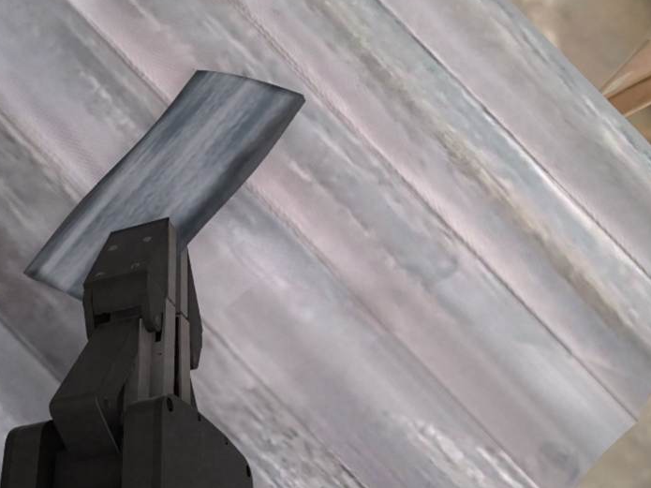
Depth-wise, of the surface at x=568, y=271 and the surface at x=167, y=149, the nearer is the surface at x=167, y=149.
The 3D distance between the surface at x=574, y=115 and the surface at x=584, y=451 comes to 17.8 cm.
The distance from the camera to the surface at x=172, y=111 is 36.2 cm.
Relative to the camera, the surface at x=574, y=115 sits at a depth of 42.9 cm.
The estimated depth of the surface at x=584, y=451 from the camera is 38.1 cm.
The distance from the camera to the surface at x=403, y=130 is 40.5 cm.
The straight-line distance between the surface at x=167, y=149 and the surface at x=403, y=130 is 12.6 cm.
